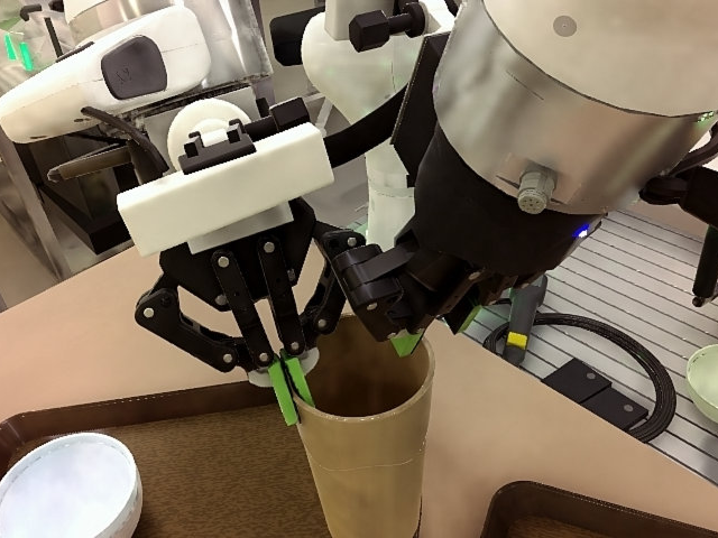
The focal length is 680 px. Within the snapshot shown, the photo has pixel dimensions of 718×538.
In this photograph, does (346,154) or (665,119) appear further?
(346,154)

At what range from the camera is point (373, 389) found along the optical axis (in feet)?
1.507

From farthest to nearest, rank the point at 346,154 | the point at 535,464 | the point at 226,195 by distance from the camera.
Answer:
the point at 535,464, the point at 346,154, the point at 226,195

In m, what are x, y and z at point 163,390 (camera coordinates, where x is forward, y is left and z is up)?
(0.719, 0.209, -0.130)

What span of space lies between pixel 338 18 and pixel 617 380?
2.358ft

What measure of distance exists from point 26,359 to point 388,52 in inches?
22.36

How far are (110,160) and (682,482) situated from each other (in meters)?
0.528

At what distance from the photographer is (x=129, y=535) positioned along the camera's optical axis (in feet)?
1.780

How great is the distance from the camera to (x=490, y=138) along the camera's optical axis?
0.209 m

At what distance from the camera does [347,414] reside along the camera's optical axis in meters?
0.470

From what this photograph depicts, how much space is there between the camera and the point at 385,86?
0.875 meters

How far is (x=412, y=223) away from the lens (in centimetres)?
28.8

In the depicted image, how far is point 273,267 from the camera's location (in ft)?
1.153

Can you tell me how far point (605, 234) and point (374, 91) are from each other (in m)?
0.479

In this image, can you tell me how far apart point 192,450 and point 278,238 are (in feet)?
1.213

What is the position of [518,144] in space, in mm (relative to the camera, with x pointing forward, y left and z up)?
(203, -48, 37)

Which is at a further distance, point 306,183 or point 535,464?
point 535,464

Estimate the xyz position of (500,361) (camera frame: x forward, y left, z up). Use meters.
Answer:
(0.714, -0.148, -0.097)

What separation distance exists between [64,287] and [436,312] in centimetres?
70.0

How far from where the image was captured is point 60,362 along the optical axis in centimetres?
76.7

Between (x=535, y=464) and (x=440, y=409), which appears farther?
(x=440, y=409)

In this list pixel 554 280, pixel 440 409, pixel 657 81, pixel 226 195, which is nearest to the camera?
pixel 657 81

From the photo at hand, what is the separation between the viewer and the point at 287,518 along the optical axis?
1.914ft
